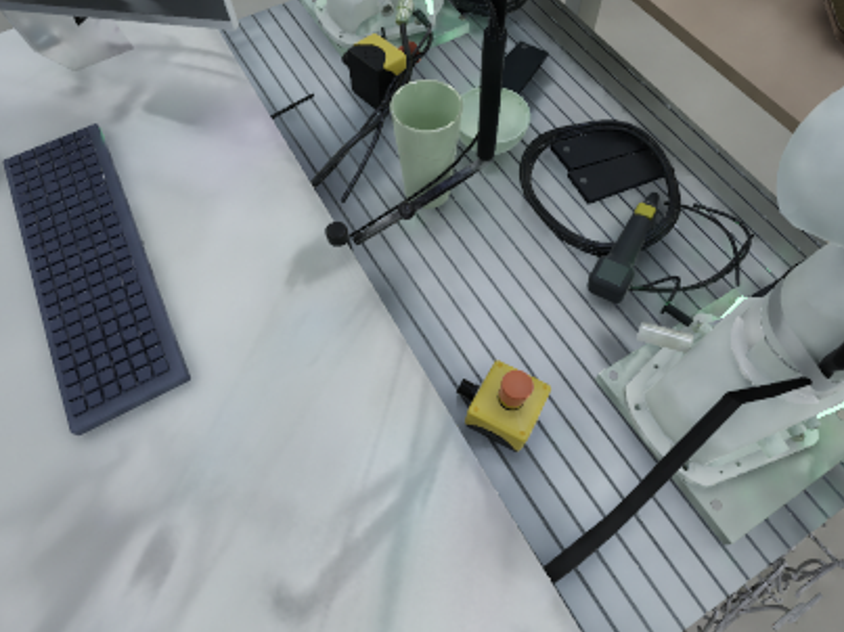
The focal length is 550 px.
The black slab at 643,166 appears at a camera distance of 81.6 centimeters.
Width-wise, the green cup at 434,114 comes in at 7.8 centimeters.
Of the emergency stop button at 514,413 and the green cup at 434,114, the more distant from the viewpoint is the green cup.
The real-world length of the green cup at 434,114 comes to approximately 11.7 centimeters.
